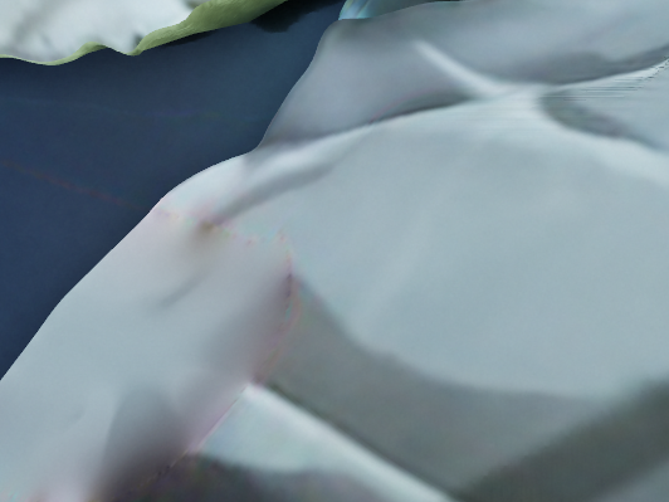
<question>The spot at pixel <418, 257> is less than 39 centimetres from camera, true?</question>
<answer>yes</answer>
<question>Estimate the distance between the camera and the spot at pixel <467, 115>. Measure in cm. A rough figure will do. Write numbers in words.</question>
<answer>twenty-two centimetres</answer>
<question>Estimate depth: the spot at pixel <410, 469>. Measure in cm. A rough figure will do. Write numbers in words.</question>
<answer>nineteen centimetres</answer>
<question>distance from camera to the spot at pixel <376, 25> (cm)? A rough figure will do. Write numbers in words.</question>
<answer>twenty-three centimetres</answer>
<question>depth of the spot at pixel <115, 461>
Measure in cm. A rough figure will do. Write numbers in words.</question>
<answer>twenty centimetres</answer>
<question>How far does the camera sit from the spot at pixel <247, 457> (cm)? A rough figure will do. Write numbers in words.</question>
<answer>nineteen centimetres</answer>
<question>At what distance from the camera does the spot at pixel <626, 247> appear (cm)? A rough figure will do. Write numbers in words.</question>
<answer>twenty centimetres</answer>
